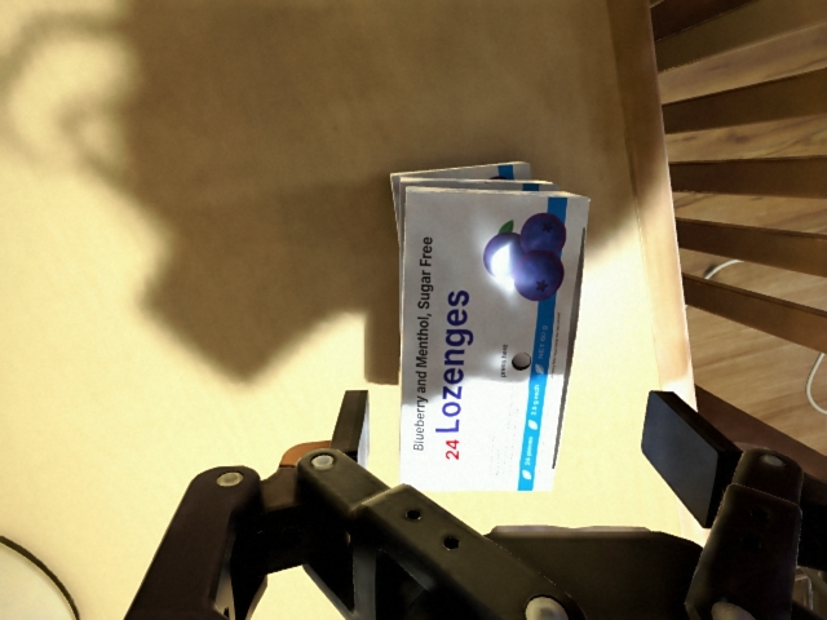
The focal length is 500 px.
estimated width of the small white box at pixel <478, 384> (inches):
2.7
length estimate for the small white box at pixel <478, 384> (inches):
4.7
distance camera to the small white box at pixel <478, 384> (inches):
7.6
